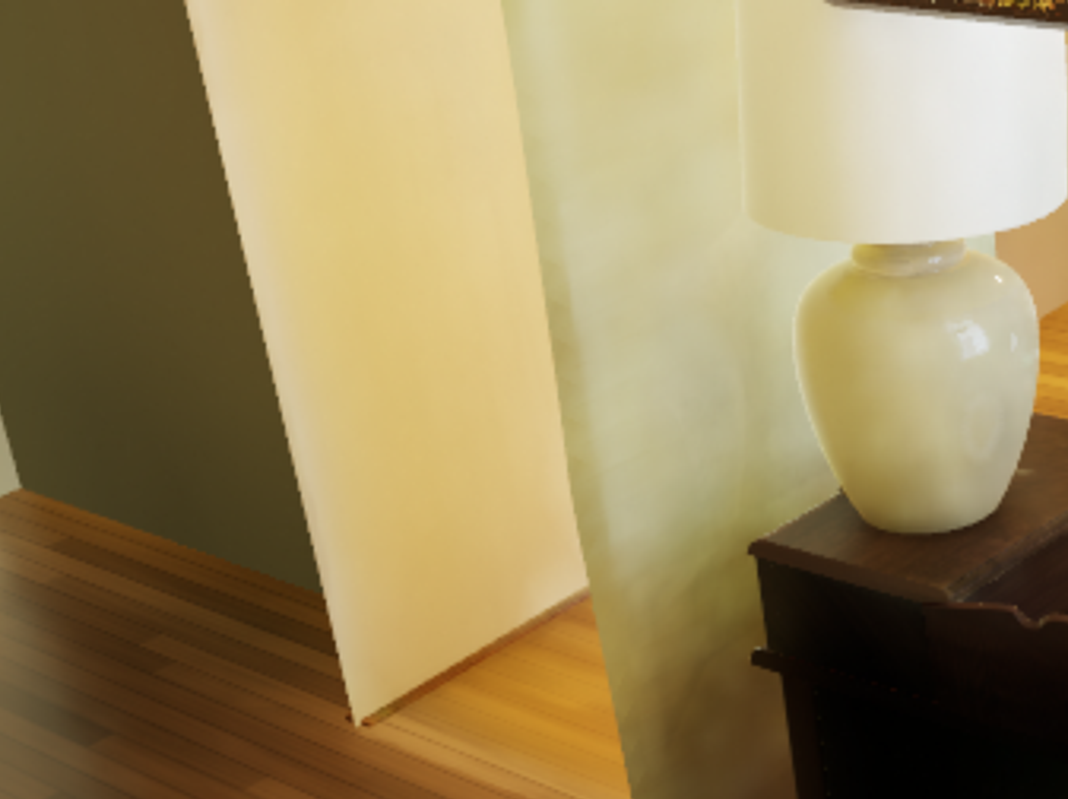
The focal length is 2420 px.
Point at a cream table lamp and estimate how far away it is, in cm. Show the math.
Position in the image: (933, 318)
Edge pixels: (799, 385), (1035, 385)
Size in pixels = 1035 - 799 = 236 px
Actual size ≈ 21.5 cm
Depth = focal length · actual size / size in pixels = 2420 · 21.5 / 236 = 220.5 cm
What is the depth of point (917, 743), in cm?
226.3
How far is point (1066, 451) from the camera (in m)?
2.39
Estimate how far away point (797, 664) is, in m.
2.32
